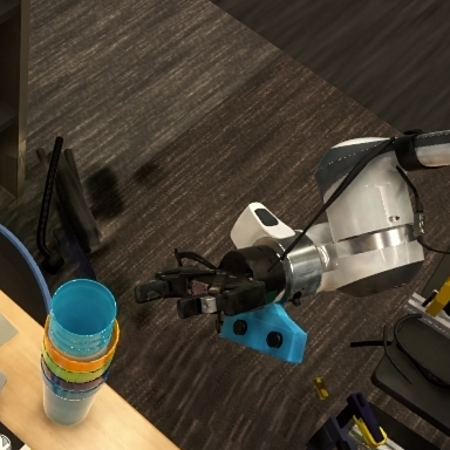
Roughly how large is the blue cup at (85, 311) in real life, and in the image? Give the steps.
True size ≈ 7.5 cm
Opposite edges: (50, 311), (116, 311)
Apparent size = 116 - 50 = 66 px
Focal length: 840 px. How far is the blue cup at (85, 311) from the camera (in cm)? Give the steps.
Distance = focal length · true size / apparent size = 840 · 7.5 / 66 = 95.5 cm
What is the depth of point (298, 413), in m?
2.329
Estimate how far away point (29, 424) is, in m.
1.161
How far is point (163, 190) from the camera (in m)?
2.690
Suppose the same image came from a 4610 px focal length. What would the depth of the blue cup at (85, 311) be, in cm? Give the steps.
Distance = focal length · true size / apparent size = 4610 · 7.5 / 66 = 523.9 cm
